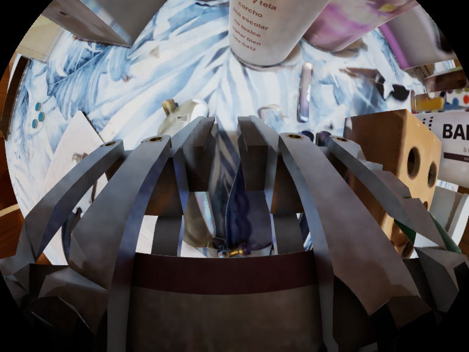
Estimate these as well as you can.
Relative to the fingertips, the closer of pixel column 291, row 88 and pixel column 152, row 50 is pixel column 291, row 88.
The distance from the fingertips to pixel column 214, row 51 is 8.5 cm.
